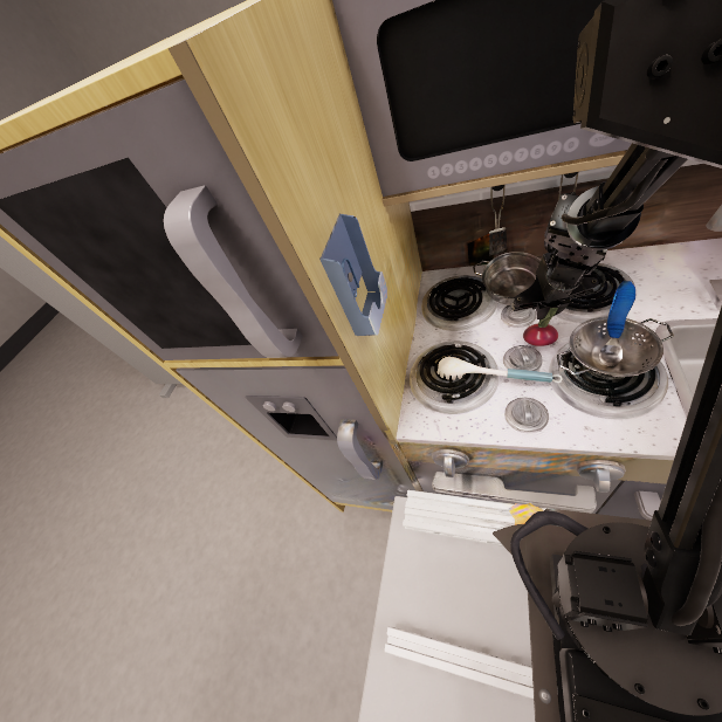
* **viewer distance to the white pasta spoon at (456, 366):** 50.3 centimetres.
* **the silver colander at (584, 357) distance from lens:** 45.8 centimetres.
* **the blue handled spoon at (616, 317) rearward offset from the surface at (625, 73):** 34.1 centimetres.
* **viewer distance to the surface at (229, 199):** 25.6 centimetres.
